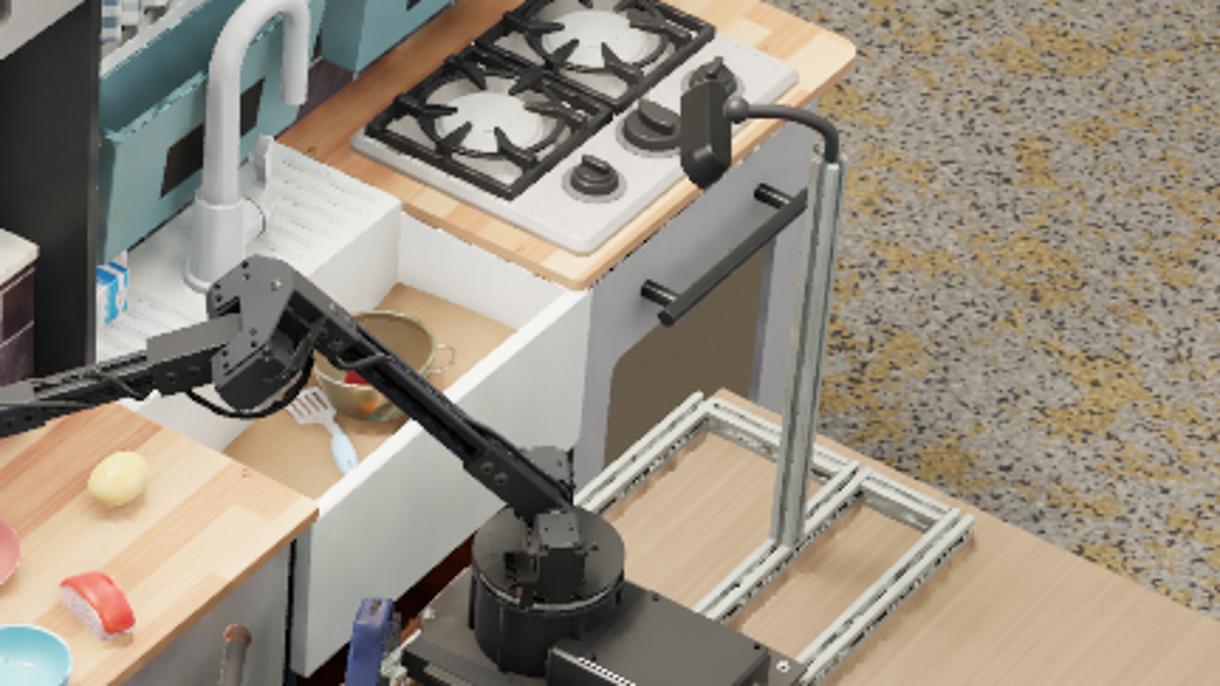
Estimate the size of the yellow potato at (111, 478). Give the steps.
Actual size ≈ 3.8 cm
Opposite edges: (90, 478), (146, 478)
Size in the image = 146 - 90 = 56 px
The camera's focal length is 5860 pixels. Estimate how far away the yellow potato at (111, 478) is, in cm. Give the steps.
Depth = focal length * actual size / size in the image = 5860 * 3.8 / 56 = 397.6 cm
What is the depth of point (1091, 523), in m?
4.898
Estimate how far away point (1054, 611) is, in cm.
397.8
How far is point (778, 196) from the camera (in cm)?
443.1
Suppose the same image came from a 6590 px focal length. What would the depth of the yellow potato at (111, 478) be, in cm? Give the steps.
Depth = focal length * actual size / size in the image = 6590 * 3.8 / 56 = 447.2 cm
